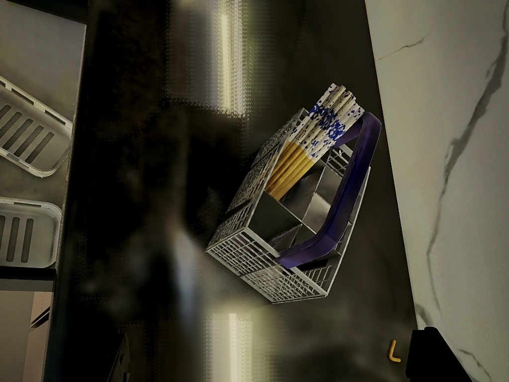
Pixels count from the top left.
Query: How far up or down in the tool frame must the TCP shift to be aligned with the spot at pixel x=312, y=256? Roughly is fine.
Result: It's 16 centimetres down in the gripper's frame.
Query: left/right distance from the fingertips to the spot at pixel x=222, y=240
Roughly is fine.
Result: Roughly 5 centimetres left.
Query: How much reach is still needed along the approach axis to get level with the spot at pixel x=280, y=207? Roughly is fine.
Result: 39 centimetres in the pointing direction.
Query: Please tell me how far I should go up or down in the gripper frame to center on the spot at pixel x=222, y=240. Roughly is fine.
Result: You'd move 18 centimetres down.
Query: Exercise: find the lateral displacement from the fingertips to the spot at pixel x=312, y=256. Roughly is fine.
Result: Best guess: 6 centimetres right.
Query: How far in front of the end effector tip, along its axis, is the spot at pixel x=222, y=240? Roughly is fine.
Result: About 39 centimetres, forward only.
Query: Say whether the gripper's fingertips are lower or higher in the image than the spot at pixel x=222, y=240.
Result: The gripper's fingertips are lower in the image.
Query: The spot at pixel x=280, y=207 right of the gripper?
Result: yes
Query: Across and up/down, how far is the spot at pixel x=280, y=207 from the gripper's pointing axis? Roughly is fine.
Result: Move 3 centimetres right and 13 centimetres down.
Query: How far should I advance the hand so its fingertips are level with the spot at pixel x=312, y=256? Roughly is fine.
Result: Around 31 centimetres forward.
